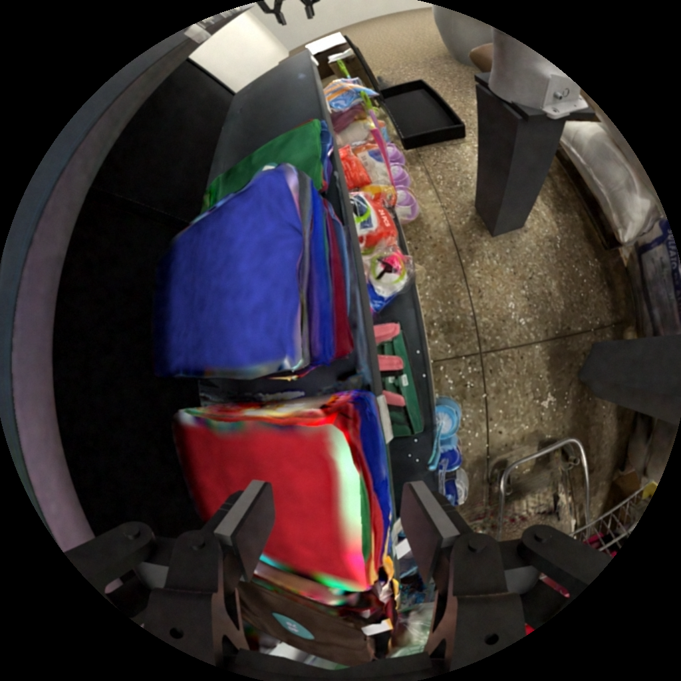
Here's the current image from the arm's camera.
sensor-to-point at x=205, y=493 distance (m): 0.282
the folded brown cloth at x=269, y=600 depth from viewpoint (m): 0.176
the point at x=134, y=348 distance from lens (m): 0.347
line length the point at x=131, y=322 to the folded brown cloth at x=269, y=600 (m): 0.525
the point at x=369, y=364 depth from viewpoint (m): 0.306
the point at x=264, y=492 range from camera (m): 0.071
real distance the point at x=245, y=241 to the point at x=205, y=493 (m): 0.366
